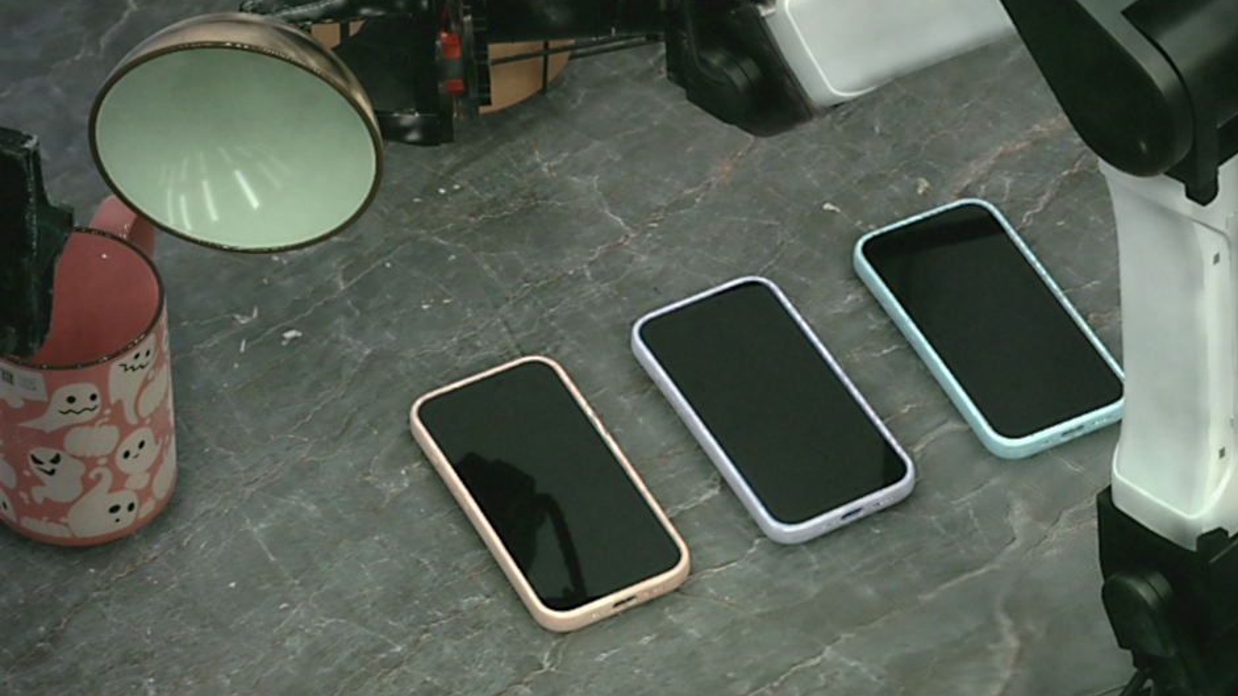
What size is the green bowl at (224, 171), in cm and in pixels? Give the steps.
Actual span ~ 12.4 cm
Edges: (88, 133), (380, 133)
Span in the image = 380 - 88 = 292 px
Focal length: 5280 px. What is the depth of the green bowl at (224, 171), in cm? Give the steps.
Distance = focal length * actual span / span in the image = 5280 * 12.4 / 292 = 224.2 cm
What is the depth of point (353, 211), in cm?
222.9
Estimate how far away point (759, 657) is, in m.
2.331
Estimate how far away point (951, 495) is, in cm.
240.3
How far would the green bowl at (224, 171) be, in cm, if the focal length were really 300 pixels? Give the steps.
Distance = focal length * actual span / span in the image = 300 * 12.4 / 292 = 12.7 cm
